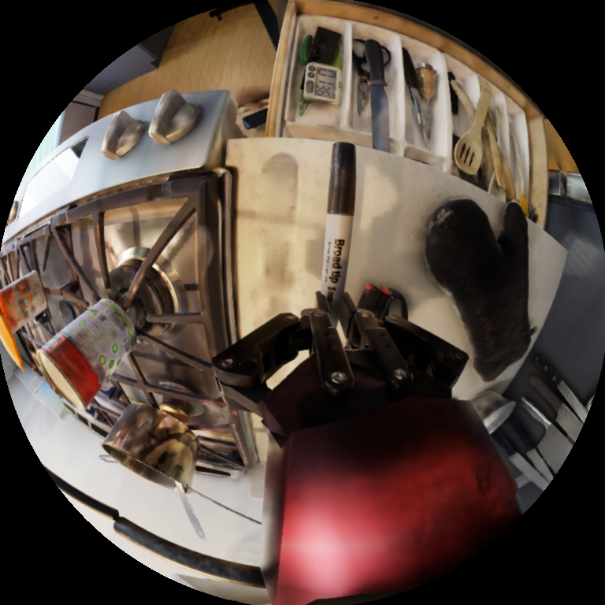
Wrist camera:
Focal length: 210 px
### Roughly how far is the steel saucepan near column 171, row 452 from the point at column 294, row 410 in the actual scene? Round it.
29 cm

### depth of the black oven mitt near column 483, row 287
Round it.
18 cm

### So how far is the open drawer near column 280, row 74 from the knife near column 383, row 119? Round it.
17 cm

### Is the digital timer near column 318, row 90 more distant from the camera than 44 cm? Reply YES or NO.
NO

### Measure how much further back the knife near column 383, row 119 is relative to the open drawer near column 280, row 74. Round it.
6 cm

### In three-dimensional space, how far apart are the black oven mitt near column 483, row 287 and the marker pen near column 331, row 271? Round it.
19 cm

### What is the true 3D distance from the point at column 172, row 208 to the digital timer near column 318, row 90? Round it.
29 cm

